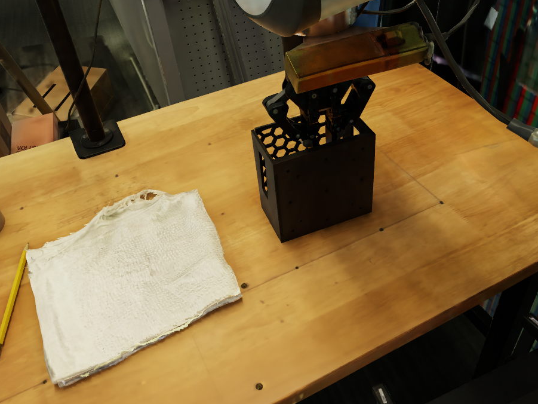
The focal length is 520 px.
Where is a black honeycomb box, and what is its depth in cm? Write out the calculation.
Position in the image: (313, 181)
Opposite edges: (258, 185), (374, 169)
Span in the image = √((374 - 258)² + (185 - 169)²) = 117 px
True span ≈ 15.2 cm
Distance = focal length × true span / span in the image = 520 × 15.2 / 117 = 67.6 cm
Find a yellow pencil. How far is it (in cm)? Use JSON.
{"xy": [17, 279], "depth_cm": 65.5}
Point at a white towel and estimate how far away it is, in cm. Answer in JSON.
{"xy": [119, 307], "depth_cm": 61.0}
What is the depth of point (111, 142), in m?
0.87
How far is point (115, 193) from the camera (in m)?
0.78
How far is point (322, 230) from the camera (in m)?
0.70
